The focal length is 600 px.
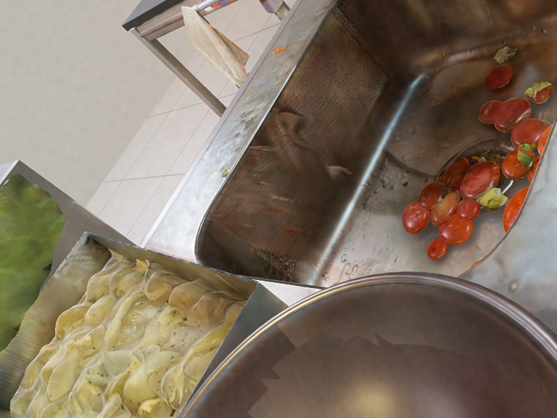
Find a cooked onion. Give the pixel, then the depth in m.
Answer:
[150, 363], 0.512 m

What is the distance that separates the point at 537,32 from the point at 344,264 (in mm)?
363

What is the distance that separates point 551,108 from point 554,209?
0.335m

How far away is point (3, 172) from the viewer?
1745 millimetres

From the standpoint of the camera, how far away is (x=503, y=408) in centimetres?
27.5

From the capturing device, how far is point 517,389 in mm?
262

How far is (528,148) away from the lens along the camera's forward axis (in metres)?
0.611

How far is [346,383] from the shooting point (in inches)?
13.55

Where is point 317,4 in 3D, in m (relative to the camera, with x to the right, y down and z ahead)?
(0.053, -0.279, 0.826)

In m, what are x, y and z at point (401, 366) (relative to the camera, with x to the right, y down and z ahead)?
(0.066, 0.084, 0.324)

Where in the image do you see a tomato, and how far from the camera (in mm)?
(513,107), 668 mm

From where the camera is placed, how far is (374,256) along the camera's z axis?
2.272 ft

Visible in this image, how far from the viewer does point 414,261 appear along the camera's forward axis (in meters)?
0.646

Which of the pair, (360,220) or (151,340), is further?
(360,220)

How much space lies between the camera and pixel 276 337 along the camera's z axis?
352mm

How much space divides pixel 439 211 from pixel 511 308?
0.412m

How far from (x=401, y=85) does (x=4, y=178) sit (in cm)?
122.6

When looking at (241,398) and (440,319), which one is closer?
(440,319)
